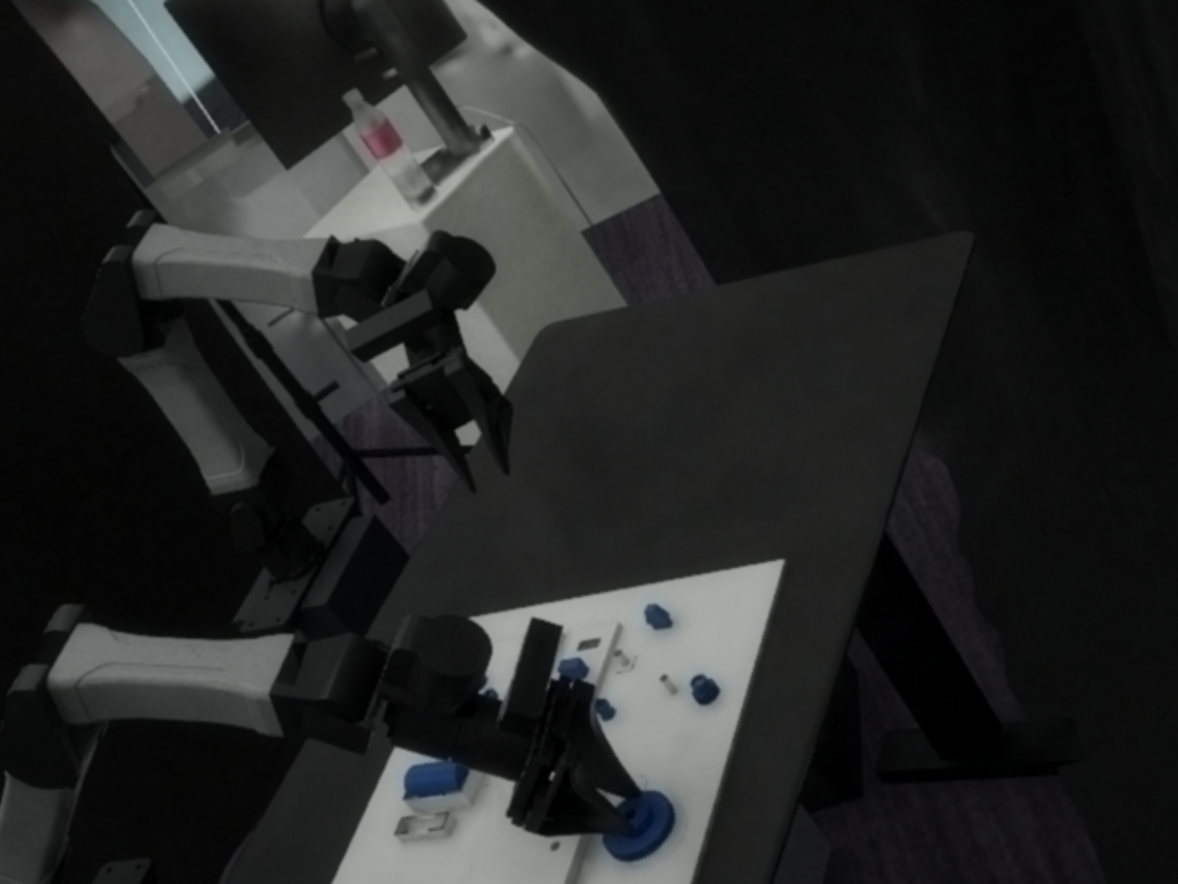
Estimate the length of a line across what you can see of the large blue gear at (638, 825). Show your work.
Real size: about 6.2 cm
Endpoints: (610, 854), (666, 798)
Size in pixels = sqrt((666 - 610)^2 + (854 - 798)^2) = 79 px
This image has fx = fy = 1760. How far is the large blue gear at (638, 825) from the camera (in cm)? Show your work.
Distance from the camera = focal length * real size / size in pixels = 1760 * 6.2 / 79 = 138.1 cm
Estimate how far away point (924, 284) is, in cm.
186.6
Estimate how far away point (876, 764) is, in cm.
239.0
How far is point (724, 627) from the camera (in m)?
1.579
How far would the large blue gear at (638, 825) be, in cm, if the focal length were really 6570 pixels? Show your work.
Distance from the camera = focal length * real size / size in pixels = 6570 * 6.2 / 79 = 515.6 cm
